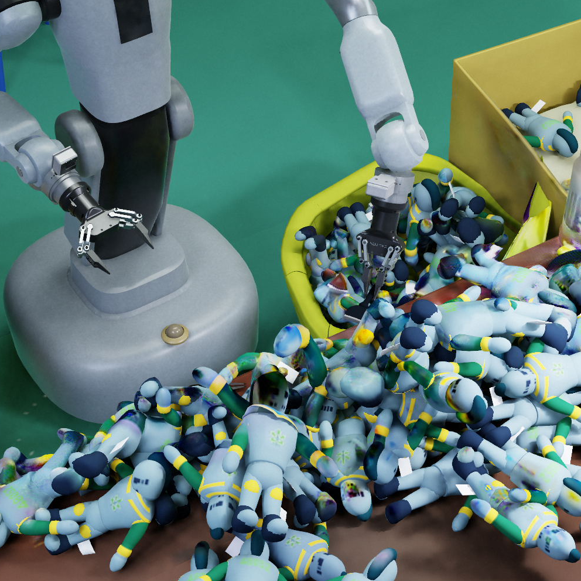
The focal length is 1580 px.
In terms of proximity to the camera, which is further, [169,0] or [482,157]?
[482,157]

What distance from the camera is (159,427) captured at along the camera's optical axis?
2695 millimetres

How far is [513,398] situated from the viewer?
2.79 meters

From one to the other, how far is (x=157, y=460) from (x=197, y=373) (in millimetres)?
162

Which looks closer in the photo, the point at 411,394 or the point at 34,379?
the point at 411,394

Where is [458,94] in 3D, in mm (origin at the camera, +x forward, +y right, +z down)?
(3703, 395, -459)

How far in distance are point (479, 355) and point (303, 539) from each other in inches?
17.74

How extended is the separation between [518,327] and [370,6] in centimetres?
67.3

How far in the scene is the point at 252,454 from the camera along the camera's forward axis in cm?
260.0

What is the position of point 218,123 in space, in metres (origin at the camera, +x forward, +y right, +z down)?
(4.607, -0.209, -0.488)

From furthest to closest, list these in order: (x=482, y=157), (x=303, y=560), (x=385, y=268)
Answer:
(x=482, y=157) → (x=385, y=268) → (x=303, y=560)

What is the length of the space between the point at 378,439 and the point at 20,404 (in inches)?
54.17

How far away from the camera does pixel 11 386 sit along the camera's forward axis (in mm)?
3860

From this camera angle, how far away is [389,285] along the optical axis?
3732 millimetres

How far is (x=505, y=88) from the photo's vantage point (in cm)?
381.0

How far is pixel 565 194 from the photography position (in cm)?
342.6

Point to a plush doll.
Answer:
(556,140)

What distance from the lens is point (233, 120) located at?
4614 millimetres
